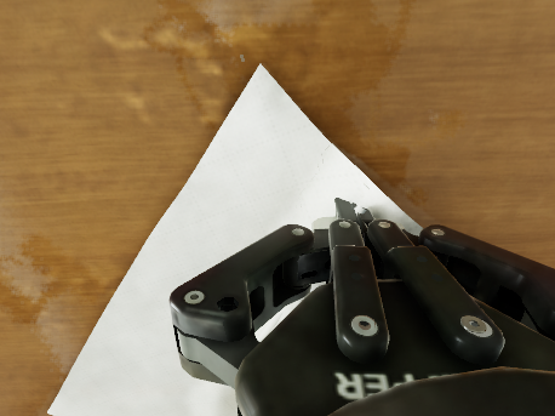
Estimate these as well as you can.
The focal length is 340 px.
The depth at the spot at (7, 208) is eighteen centimetres.
Looking through the camera, the spot at (373, 26) is about fifteen centimetres away.
The spot at (219, 27) has a depth from the camera of fifteen centimetres.
Between the spot at (29, 98) and the spot at (18, 351), the greater distance from the camera belongs to the spot at (18, 351).
The distance between the lens and the spot at (356, 363) is seven centimetres.
From the spot at (219, 27) to the spot at (356, 363) it is fourteen centimetres.
Going straight from the spot at (18, 351) to the spot at (373, 26) covers twenty-eight centimetres.
The spot at (136, 241) lies at roughly nineteen centimetres from the camera.
